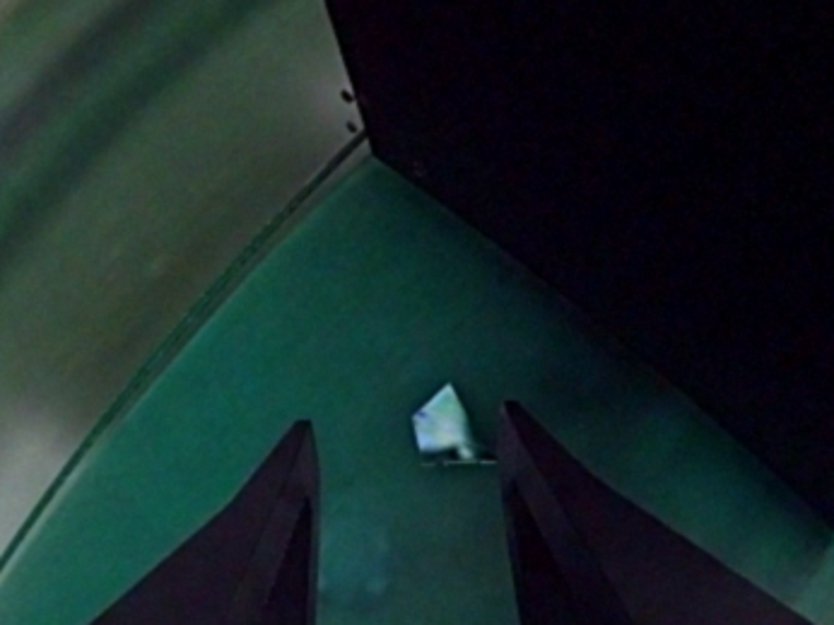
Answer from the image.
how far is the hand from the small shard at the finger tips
43 millimeters.

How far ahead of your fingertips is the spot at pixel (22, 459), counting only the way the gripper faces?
41 millimeters.

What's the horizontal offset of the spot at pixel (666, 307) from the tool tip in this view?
Right 57 millimeters.

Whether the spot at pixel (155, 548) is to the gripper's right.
No.

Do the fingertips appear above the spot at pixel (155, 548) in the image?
Yes.

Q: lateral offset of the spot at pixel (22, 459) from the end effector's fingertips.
Left 133 millimeters.

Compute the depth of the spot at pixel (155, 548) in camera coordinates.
164 millimeters.

